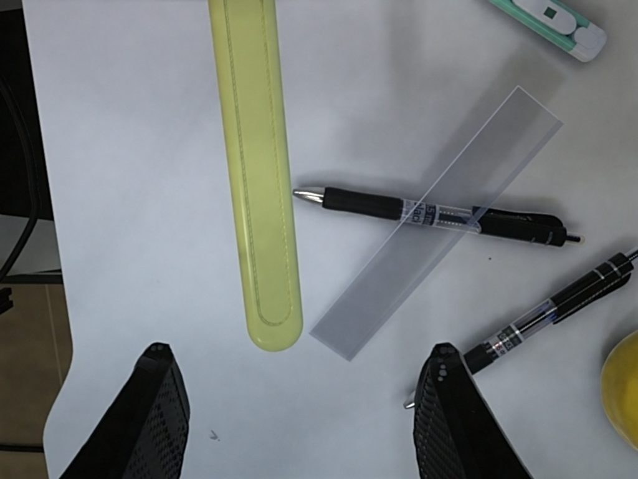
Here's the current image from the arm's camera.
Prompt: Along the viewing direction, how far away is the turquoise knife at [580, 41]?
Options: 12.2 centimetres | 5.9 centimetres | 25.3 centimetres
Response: 25.3 centimetres

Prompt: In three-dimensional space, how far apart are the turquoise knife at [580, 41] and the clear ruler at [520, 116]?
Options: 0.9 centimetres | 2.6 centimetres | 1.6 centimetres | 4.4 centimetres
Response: 4.4 centimetres

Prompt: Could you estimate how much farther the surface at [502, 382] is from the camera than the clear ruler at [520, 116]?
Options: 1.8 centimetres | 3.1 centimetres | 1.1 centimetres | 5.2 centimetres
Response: 5.2 centimetres

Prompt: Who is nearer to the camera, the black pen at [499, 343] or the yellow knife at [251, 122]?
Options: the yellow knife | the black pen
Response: the yellow knife

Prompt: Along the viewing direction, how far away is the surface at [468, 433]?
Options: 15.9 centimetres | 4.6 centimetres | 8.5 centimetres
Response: 8.5 centimetres

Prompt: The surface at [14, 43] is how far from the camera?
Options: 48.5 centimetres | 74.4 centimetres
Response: 74.4 centimetres

